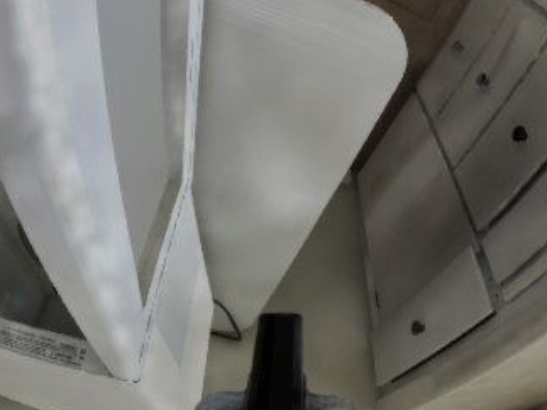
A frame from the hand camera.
### How far does the camera sit from the white microwave located at (109, 90) in centimeters? Number only.
18.6

### What is the Euclidean distance between point (5, 41) and the white microwave located at (109, 90) in centimeters? Number only.
7.9

### point (312, 94) vs point (337, 229), which is further away
point (337, 229)

### how far is it point (312, 94) to point (337, 229)
In centimeters, please. Number only.
86.0

